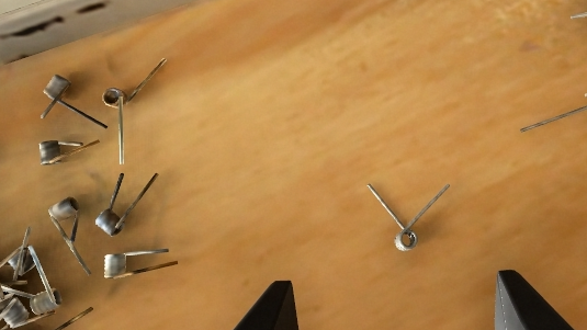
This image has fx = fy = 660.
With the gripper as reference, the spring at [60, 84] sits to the left.
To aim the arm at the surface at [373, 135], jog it three millimetres to the left and six millimetres up.
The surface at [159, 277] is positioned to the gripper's left.
